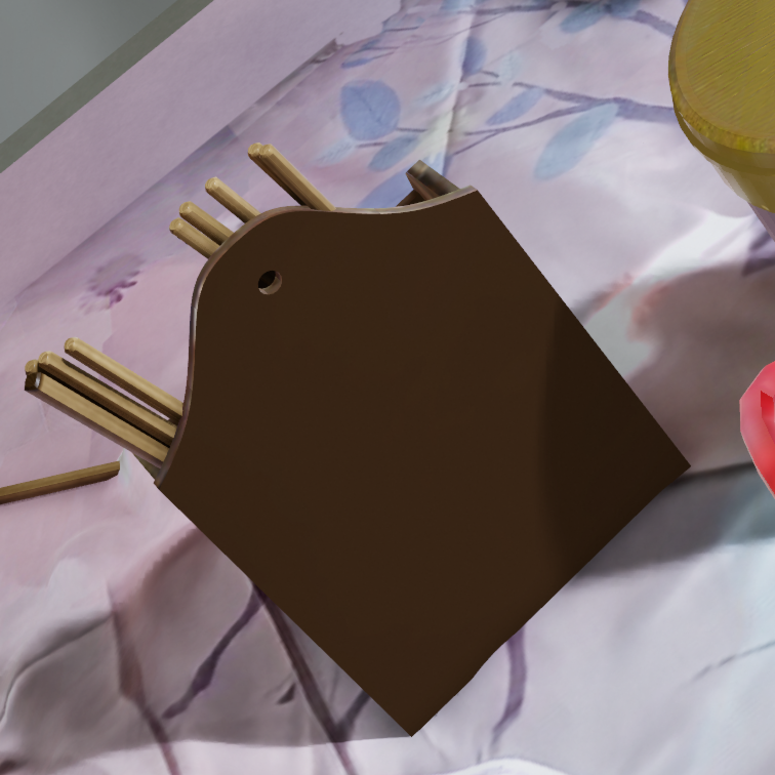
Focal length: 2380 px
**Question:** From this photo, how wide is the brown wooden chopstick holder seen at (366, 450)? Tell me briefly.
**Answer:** Probably around 139 mm.

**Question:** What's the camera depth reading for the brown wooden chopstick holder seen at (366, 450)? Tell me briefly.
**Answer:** 780 mm, roughly.

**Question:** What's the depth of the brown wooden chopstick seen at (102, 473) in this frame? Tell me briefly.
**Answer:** Maybe 1032 mm.

